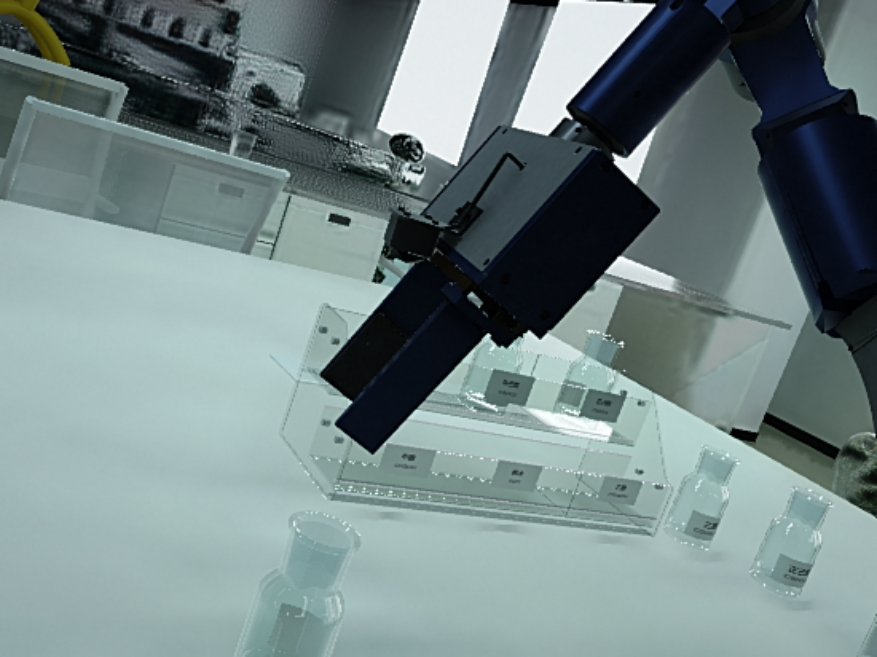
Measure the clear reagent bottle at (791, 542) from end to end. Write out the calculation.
True span ~ 9.5 cm
Edge pixels: (771, 590), (814, 492)
Span in the image = sqrt((814 - 771)**2 + (590 - 492)**2) = 107 px
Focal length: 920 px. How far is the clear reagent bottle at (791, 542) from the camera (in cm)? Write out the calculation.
Depth = focal length * true span / span in the image = 920 * 9.5 / 107 = 81.7 cm
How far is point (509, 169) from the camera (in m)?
0.490
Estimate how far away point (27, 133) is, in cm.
148.0
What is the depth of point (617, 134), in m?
0.471
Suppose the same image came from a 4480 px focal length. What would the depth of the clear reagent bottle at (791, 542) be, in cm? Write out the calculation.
Depth = focal length * true span / span in the image = 4480 * 9.5 / 107 = 397.8 cm
